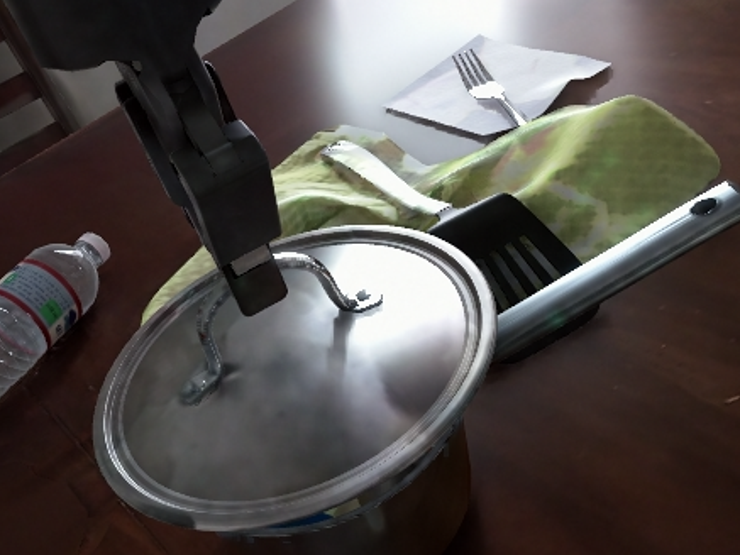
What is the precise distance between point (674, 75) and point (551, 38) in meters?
0.153

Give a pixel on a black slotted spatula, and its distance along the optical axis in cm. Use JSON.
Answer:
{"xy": [478, 230], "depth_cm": 52.9}

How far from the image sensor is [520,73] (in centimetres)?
78.2

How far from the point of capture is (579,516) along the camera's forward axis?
1.360ft

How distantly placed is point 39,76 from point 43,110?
0.151 metres

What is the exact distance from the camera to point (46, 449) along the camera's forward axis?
0.551m

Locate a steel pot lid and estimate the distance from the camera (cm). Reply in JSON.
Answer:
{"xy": [182, 388], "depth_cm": 38.1}

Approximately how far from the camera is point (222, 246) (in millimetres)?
297

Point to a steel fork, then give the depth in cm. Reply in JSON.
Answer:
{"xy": [491, 90], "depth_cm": 76.5}

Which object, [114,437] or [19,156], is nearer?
[114,437]

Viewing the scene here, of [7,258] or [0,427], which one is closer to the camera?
[0,427]

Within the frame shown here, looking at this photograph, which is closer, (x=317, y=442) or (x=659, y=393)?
(x=317, y=442)

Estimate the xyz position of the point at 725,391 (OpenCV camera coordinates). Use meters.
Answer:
(0.182, 0.059, 0.450)

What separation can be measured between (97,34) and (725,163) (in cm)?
47.5

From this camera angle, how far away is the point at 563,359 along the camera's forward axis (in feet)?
1.628

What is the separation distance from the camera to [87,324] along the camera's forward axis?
65.4 cm

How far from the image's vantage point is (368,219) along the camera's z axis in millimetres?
605

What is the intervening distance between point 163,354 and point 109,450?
0.201ft

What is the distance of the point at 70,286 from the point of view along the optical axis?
24.74 inches

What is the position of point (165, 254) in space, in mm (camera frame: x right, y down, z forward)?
(-174, -19, 705)
